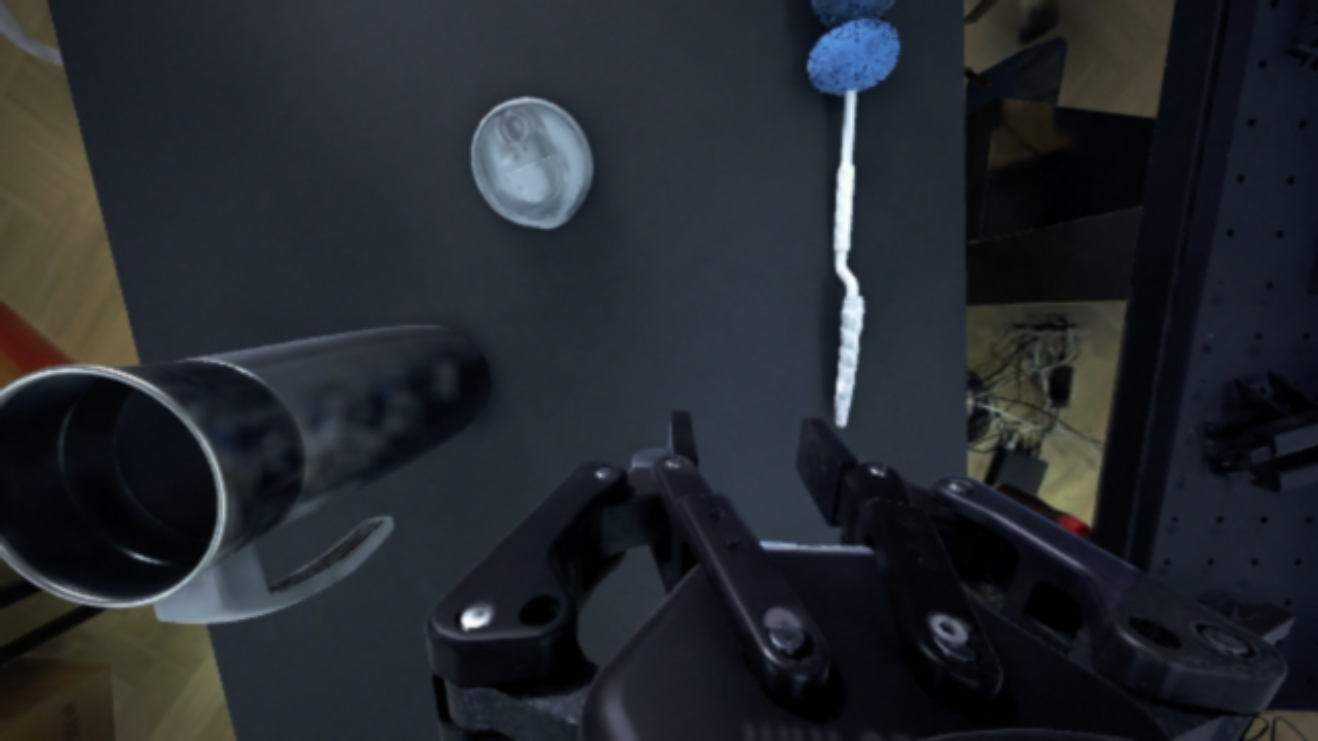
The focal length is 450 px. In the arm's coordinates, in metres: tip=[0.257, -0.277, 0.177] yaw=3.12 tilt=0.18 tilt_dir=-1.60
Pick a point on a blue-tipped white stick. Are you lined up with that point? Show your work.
Blue-tipped white stick: at (841, 58)
Going straight down, the gripper lands at: (693, 367)
Error right in the image ≈ 0.083 m
Error up in the image ≈ 0.217 m
Image right, in the arm's axes = (cos(yaw), sin(yaw)) = (cos(3.12), sin(3.12)) = (-1.000, 0.022)
Image up, in the arm's axes = (-sin(yaw), cos(yaw)) = (-0.022, -1.000)
Move = error right × image right + error up × image up = 0.083 × (-1.000, 0.022) + 0.217 × (-0.022, -1.000) = (-0.088, -0.215) m
Target = tip + move = (0.257, -0.277) + (-0.088, -0.215) = (0.169, -0.492) m
Length of the move = √((-0.088)² + (-0.215)²) = 0.232 m
Lined up (within 0.02 m)? 0.232 ≥ 0.02, so no
